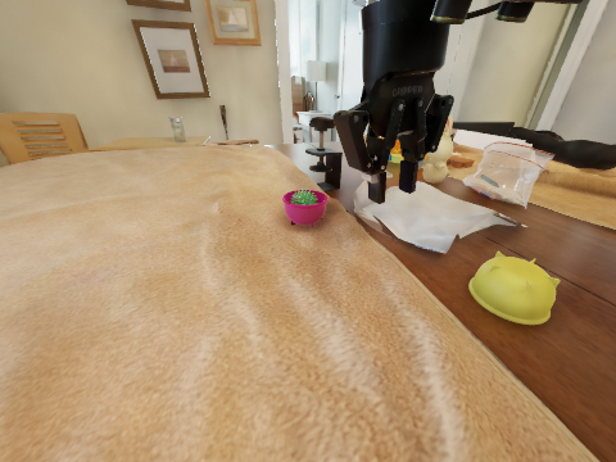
1. Please tell me the depth of the clear plastic bag at (498, 179) as seen from the camera.
roughly 399 mm
2. From this vantage point, how far off is the black bag at (601, 157)?
roughly 503 mm
3. Distance of the pink bowl at (294, 213) from the lens?
roughly 303 mm
